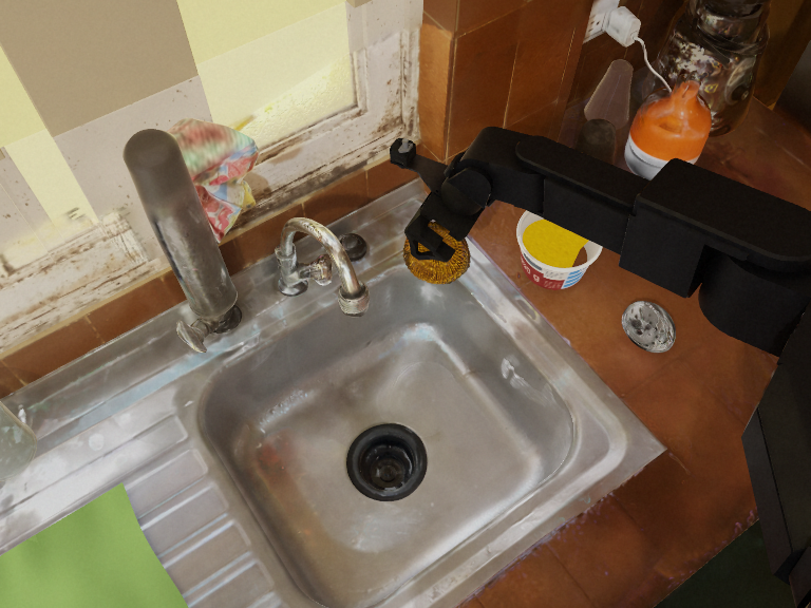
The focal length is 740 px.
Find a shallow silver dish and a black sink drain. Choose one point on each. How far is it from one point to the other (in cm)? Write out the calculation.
Shallow silver dish: at (647, 323), depth ≈ 98.3 cm
Black sink drain: at (389, 464), depth ≈ 111.0 cm
Offset in the image plane ≈ 40.8 cm
Depth offset = 111.0 - 98.3 = 12.7 cm
Distance = √(offset in the image plane² + depth offset²) = √(40.8² + 12.7²) = 42.7 cm
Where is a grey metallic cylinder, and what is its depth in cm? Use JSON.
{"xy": [145, 152], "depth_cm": 68.8}
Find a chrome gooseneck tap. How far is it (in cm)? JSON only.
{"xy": [351, 286], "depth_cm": 79.0}
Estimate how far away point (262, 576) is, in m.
0.83
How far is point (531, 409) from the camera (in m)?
1.04
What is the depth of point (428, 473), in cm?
105.2
